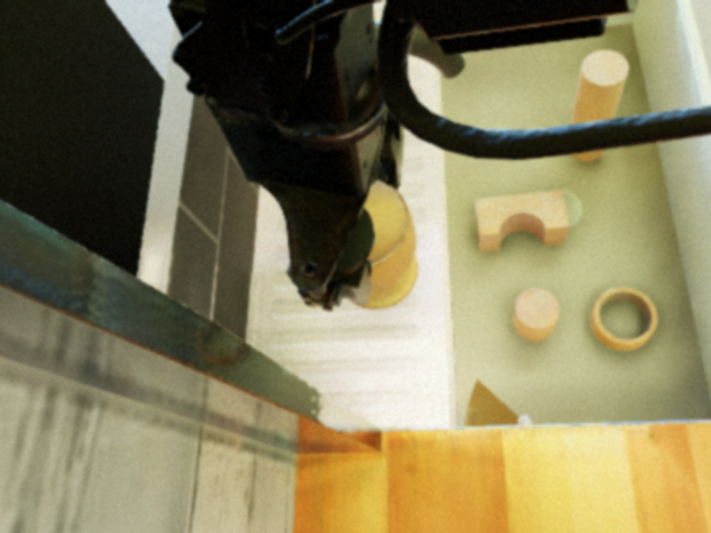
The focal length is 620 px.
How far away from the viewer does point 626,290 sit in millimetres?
406

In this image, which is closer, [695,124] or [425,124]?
[695,124]

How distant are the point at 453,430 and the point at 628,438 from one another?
0.284 ft

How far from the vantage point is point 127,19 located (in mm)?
1275

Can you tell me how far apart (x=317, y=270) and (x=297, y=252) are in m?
0.011

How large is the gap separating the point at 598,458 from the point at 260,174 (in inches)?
8.51

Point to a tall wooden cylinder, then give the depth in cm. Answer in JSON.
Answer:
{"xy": [601, 79], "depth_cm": 38.5}

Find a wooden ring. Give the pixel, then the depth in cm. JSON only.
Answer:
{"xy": [623, 293], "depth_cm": 40.9}

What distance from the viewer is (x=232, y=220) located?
354 millimetres

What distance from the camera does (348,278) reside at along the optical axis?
224mm

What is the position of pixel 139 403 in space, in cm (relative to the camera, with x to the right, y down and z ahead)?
(-6.4, 4.0, 18.5)

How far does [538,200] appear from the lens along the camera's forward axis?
42.9cm

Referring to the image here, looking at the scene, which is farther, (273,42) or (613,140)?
(273,42)

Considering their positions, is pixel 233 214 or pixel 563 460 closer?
pixel 563 460

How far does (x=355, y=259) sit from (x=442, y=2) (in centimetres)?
13.5

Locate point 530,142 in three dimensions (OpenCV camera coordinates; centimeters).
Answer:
(3.4, -2.4, 11.8)

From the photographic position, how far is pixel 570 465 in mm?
304

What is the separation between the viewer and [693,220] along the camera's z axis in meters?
0.394

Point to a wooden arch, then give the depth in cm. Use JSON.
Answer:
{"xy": [550, 229], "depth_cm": 42.0}

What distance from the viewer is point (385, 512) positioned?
0.313 meters
